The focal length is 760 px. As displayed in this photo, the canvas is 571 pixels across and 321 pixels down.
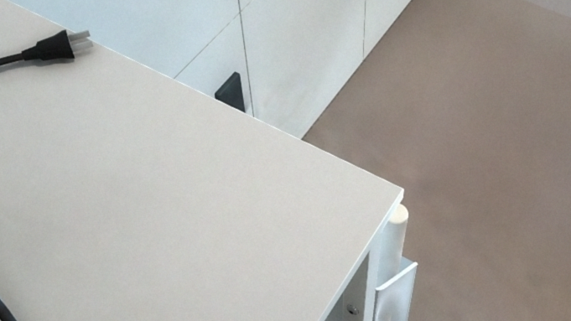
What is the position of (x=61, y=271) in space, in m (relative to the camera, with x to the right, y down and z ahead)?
(-0.141, 0.070, 0.502)

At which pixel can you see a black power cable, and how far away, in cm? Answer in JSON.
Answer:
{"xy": [51, 52], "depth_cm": 60.2}

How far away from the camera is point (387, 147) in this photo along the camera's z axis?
58.40 inches

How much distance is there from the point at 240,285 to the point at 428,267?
34.97 inches

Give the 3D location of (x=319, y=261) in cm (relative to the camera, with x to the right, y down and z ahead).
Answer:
(2.2, 6.5, 49.5)

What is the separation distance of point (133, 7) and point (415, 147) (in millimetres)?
768

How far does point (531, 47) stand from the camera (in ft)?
5.338

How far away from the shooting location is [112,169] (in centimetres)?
54.7

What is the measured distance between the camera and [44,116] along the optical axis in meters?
0.579

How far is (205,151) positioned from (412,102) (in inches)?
41.46

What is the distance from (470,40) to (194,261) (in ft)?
4.214

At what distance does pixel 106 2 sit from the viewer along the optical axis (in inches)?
32.13

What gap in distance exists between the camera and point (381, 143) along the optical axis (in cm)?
149.0

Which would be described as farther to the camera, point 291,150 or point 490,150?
point 490,150

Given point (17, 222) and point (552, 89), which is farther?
point (552, 89)

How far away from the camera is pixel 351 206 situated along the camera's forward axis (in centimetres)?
51.8

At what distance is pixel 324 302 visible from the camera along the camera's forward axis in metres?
0.477

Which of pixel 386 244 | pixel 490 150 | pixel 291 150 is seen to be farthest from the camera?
pixel 490 150
